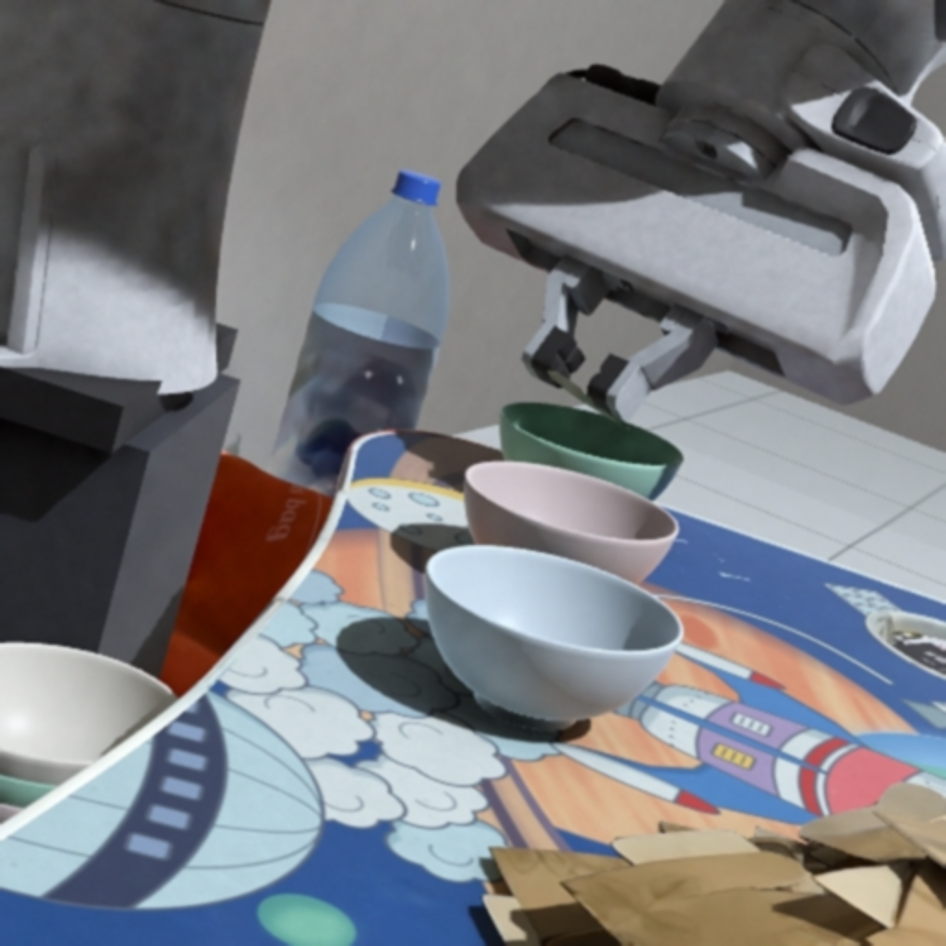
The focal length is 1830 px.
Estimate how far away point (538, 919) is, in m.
0.404
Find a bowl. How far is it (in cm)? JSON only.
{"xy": [542, 614], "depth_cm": 55.0}
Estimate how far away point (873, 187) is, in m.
0.672
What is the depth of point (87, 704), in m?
0.546
